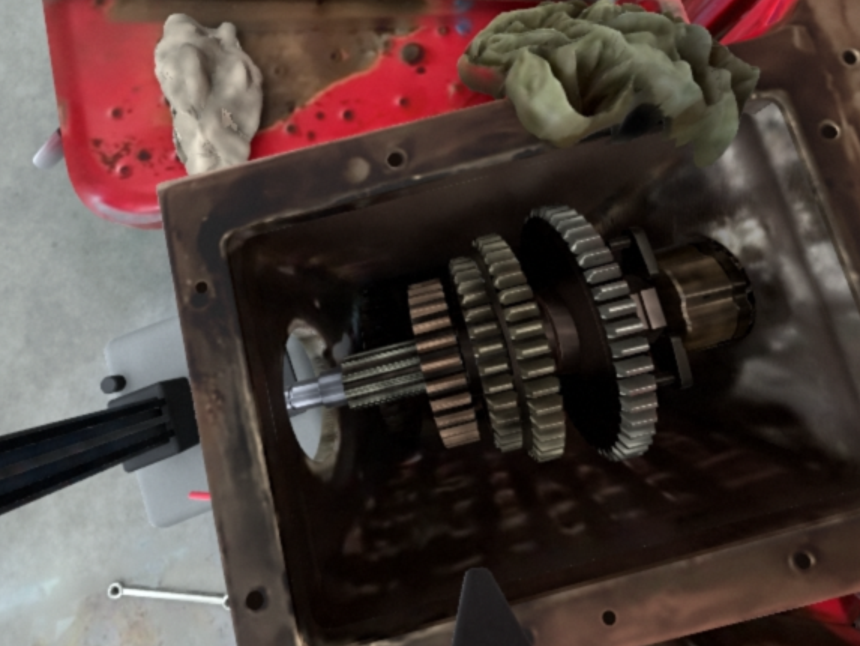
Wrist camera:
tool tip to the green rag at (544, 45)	22.1 cm
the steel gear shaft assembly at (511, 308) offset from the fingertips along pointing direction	15.1 cm
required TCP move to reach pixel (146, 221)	21.1 cm left, 8.0 cm up and 19.3 cm forward
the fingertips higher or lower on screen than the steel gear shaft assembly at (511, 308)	lower
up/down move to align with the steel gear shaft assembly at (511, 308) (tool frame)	2.8 cm up
